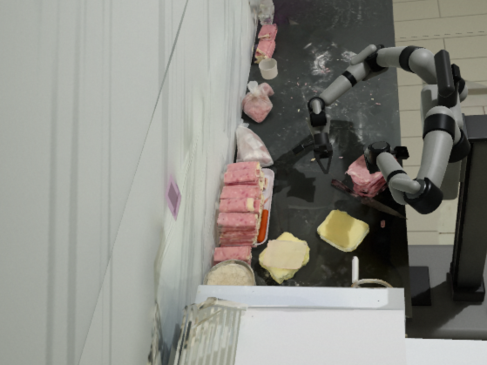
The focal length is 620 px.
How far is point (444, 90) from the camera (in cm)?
178.8
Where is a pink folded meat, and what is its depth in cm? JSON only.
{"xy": [235, 206], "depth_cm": 218.1}
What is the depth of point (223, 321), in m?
1.58
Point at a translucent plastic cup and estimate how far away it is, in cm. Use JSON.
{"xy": [267, 72], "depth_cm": 278.1}
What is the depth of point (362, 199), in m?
2.26
